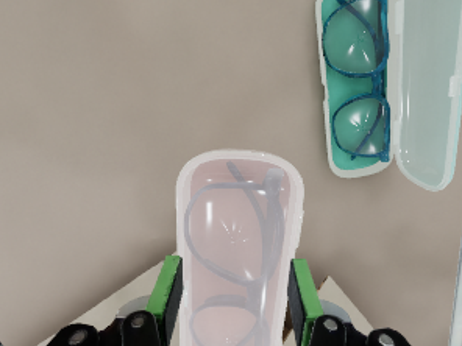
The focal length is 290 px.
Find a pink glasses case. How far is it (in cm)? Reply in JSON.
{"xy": [233, 278], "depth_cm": 13.9}
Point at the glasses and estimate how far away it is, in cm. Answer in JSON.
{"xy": [362, 112], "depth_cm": 24.6}
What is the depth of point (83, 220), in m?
0.309
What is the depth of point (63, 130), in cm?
26.7
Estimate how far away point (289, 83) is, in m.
0.255
